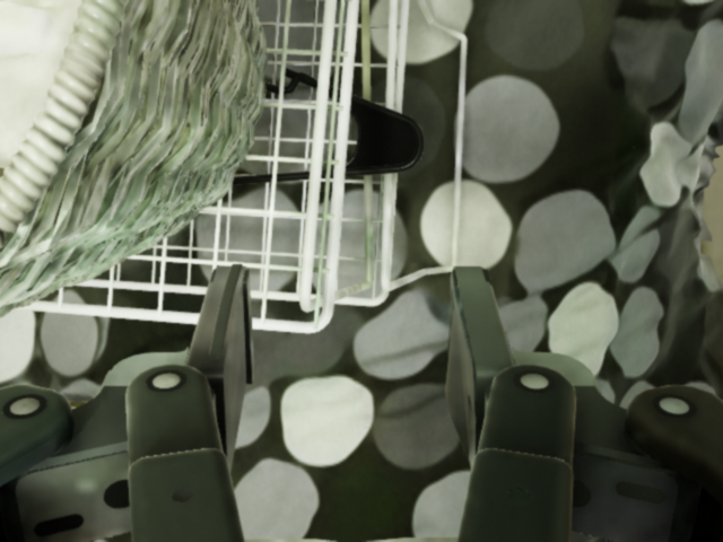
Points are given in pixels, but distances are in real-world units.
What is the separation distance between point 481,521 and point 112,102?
0.471ft

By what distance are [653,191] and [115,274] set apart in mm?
493

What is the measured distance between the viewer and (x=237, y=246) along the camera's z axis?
800 mm

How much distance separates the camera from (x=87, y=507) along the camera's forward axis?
0.428 feet

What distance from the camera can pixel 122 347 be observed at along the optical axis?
0.838 meters

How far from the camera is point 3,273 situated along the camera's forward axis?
23.7 centimetres

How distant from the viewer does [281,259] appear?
2.612ft

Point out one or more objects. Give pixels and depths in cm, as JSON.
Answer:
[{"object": "white wire shelf rack", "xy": [391, 193], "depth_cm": 62.5}]

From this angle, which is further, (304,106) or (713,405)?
(304,106)

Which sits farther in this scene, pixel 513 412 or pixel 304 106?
pixel 304 106

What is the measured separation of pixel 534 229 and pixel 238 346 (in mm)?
649

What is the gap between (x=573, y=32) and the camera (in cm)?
79.0

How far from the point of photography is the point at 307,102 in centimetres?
65.1

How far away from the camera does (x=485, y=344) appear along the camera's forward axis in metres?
0.147

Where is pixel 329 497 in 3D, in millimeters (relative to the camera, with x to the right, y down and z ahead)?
(-28, 197, 813)

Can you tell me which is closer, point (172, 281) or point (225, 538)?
point (225, 538)

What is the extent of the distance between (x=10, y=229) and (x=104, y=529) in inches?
3.24

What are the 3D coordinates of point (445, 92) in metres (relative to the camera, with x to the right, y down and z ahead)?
(0.073, -0.156, 0.815)
